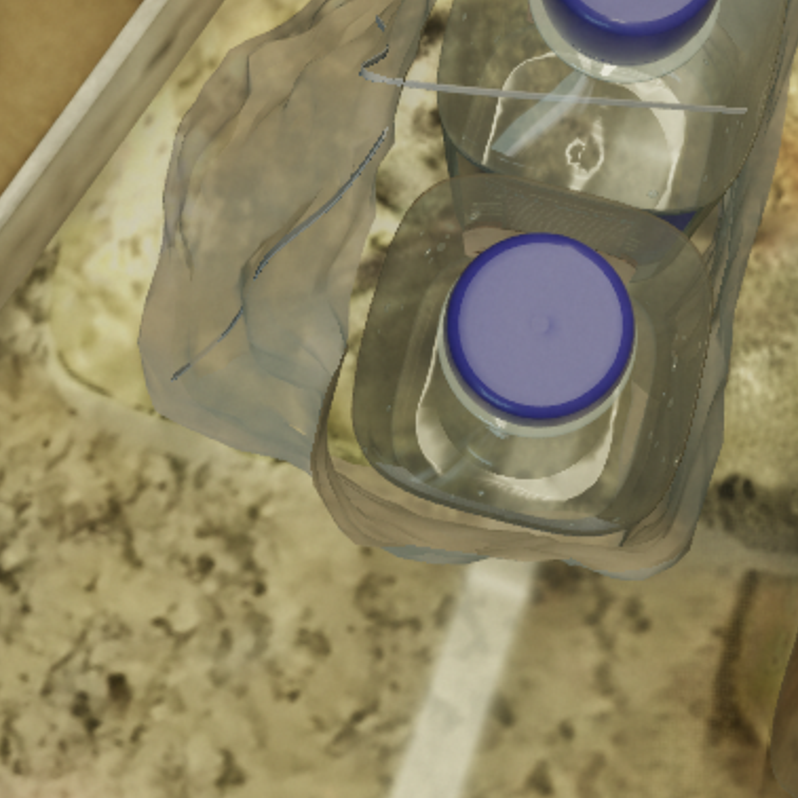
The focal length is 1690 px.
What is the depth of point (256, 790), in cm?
42.1
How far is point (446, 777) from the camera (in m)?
0.421
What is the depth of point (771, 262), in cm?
43.9
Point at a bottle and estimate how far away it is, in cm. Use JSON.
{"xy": [522, 349], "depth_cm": 25.8}
